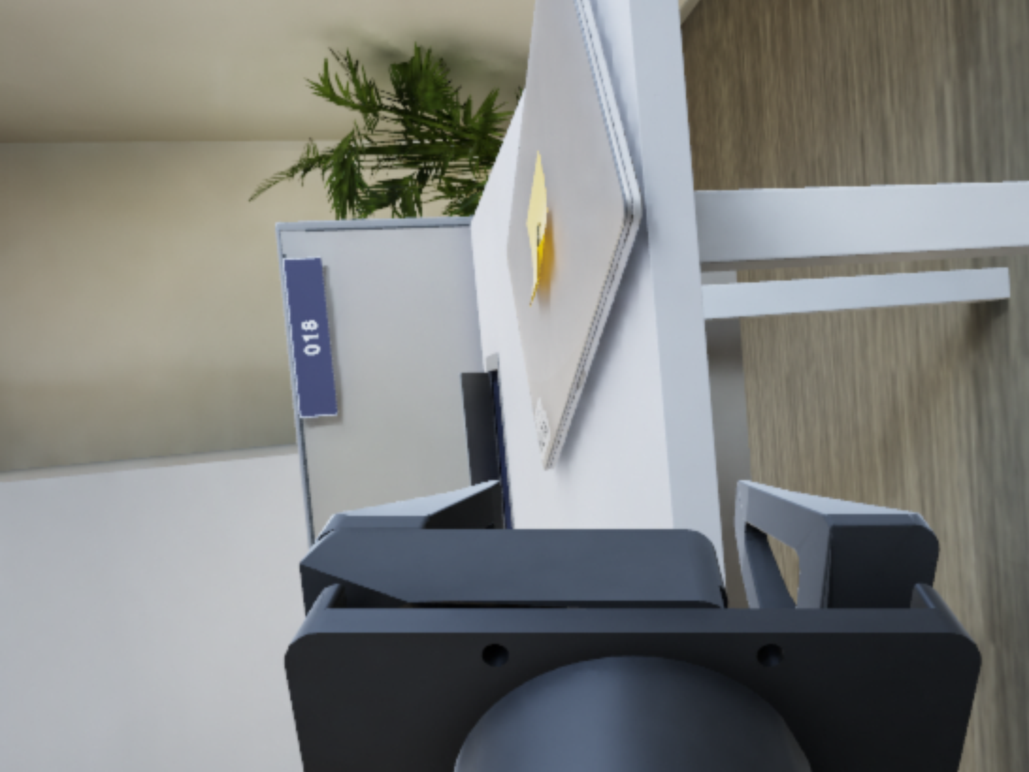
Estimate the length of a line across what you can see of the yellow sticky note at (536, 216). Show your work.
Actual size ≈ 8.6 cm
Endpoints: (536, 164), (536, 291)
Size in pixels = 291 - 164 = 127 px
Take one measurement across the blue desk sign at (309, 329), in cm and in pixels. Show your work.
Actual size ≈ 22.1 cm
Endpoints: (302, 258), (318, 416)
Size in pixels = sqrt((318 - 302)^2 + (416 - 258)^2) = 159 px
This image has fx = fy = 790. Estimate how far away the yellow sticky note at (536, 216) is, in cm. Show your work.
Distance from the camera = focal length * actual size / size in pixels = 790 * 8.6 / 127 = 53.5 cm
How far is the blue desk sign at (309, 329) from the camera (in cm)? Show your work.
Distance from the camera = focal length * actual size / size in pixels = 790 * 22.1 / 159 = 109.8 cm
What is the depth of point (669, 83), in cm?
37.0
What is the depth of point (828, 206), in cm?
56.4
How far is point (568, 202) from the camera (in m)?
0.450
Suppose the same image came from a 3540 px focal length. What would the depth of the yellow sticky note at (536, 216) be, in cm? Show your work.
Distance from the camera = focal length * actual size / size in pixels = 3540 * 8.6 / 127 = 239.7 cm
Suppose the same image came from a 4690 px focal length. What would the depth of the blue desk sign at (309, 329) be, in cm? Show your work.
Distance from the camera = focal length * actual size / size in pixels = 4690 * 22.1 / 159 = 651.9 cm
